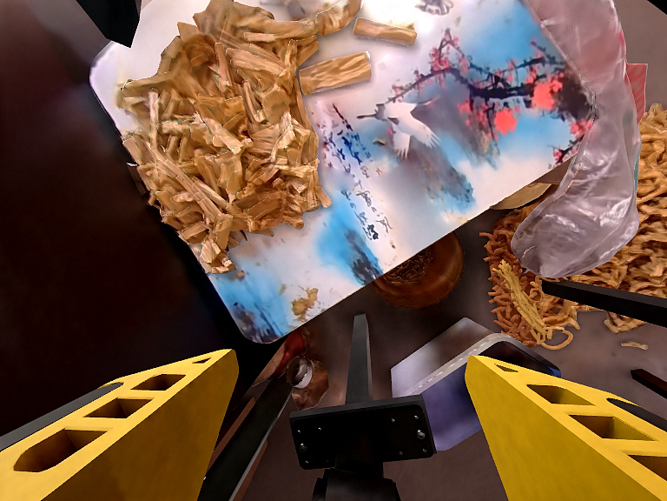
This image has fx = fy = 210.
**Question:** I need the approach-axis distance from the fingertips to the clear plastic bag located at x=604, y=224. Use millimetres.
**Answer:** 200 millimetres or so.

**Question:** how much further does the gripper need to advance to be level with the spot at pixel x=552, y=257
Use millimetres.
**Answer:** Approx. 228 millimetres.

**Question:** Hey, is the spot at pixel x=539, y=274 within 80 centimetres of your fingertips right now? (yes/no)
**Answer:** yes

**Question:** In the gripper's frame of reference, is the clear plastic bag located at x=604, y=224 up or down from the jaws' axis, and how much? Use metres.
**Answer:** Go 0.019 metres up.

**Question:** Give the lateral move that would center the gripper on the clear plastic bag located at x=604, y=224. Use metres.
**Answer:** 0.309 metres to the right, approximately.

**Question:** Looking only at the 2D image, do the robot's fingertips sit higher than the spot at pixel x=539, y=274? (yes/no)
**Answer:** No.

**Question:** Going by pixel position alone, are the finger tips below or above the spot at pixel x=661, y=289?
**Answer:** The finger tips appear below the spot at pixel x=661, y=289 in the picture.

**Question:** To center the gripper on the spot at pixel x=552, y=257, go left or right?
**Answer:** Hmm, right.

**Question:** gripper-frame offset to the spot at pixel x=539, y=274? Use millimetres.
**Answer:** Move the gripper 294 millimetres to the right, 67 millimetres down and 241 millimetres forward.

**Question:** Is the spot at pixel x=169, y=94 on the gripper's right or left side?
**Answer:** I'd say left.

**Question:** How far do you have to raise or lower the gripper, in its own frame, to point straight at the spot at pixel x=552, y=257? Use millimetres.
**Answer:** Move the gripper 33 millimetres down.

